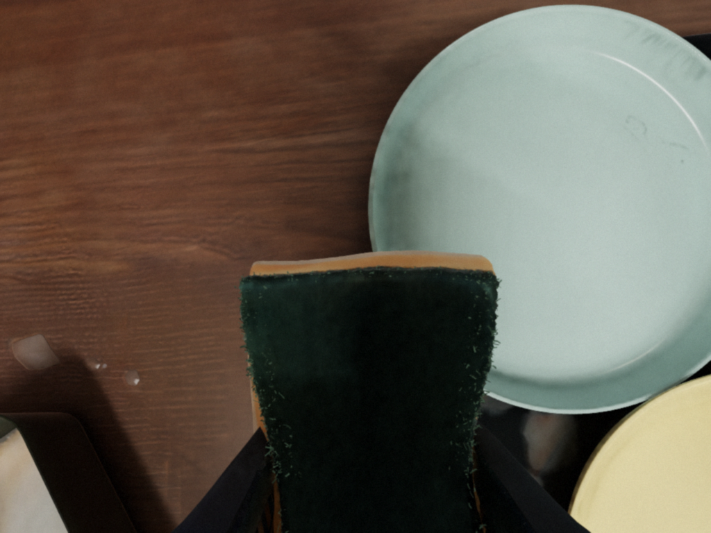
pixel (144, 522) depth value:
8.7 inches
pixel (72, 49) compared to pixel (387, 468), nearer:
pixel (387, 468)
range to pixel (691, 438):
7.5 inches
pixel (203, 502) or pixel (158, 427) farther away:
pixel (158, 427)
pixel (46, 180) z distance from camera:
10.2 inches
